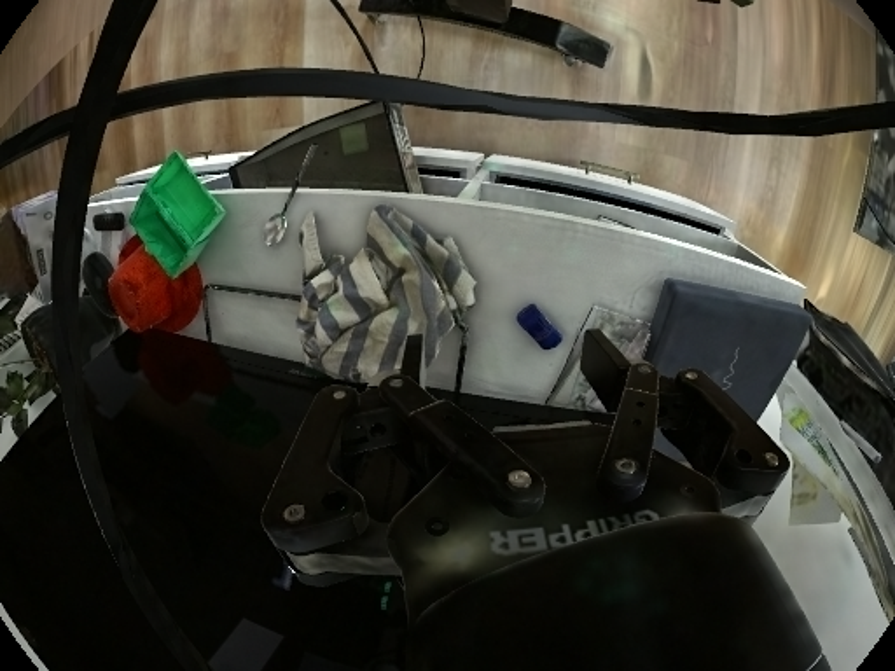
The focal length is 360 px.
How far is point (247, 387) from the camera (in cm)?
48.0
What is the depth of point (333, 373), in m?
0.489
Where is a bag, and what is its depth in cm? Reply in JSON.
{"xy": [803, 442], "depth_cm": 38.5}
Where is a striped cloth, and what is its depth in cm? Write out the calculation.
Location: (360, 320)
Edge pixels: (302, 290), (473, 297)
Size in the image = √((473 - 302)² + (297 - 290)²) = 171 px
Real size ≈ 22.1 cm
Depth = focal length · real size / size in the image = 360 · 22.1 / 171 = 46.5 cm
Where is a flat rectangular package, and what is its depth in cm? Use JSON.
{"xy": [609, 317], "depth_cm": 44.4}
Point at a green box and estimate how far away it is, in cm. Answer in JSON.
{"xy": [187, 207], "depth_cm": 44.6}
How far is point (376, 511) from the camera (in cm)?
35.0
